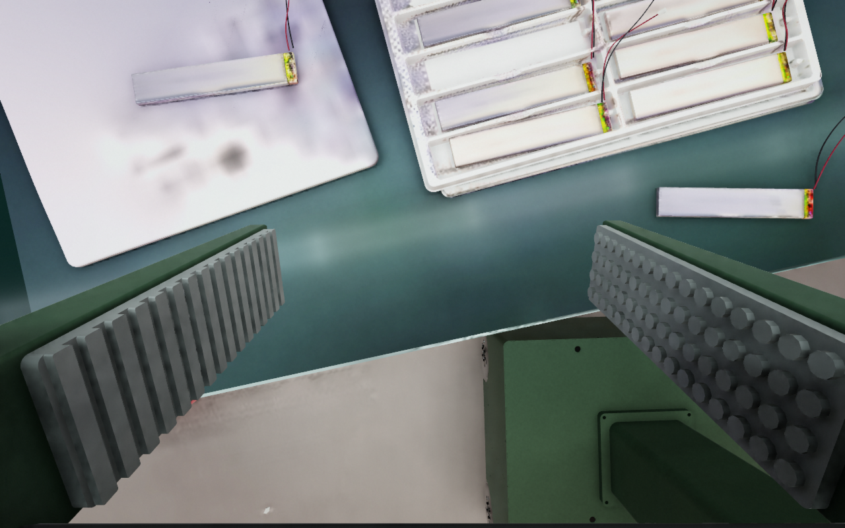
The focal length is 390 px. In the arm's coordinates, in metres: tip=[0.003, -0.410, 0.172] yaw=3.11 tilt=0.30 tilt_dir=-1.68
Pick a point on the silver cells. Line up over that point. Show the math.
Silver cells: pixel (761, 70)
Going straight down, the gripper lands at: (424, 257)
Gap right in the picture ≈ 0.265 m
Gap up in the picture ≈ 0.144 m
Picture right, in the arm's axes = (cos(yaw), sin(yaw)) = (cos(3.11), sin(3.11)) = (-1.000, 0.032)
Picture up, in the arm's axes = (-sin(yaw), cos(yaw)) = (-0.032, -1.000)
Move = gap right · picture right + gap up · picture up = 0.265 · (-1.000, 0.032) + 0.144 · (-0.032, -1.000) = (-0.270, -0.136) m
New position = tip + move = (0.003, -0.410) + (-0.270, -0.136) = (-0.267, -0.546) m
Length of the move = √((-0.270)² + (-0.136)²) = 0.302 m
Already lined up (within 0.02 m)? 0.302 ≥ 0.02, so no
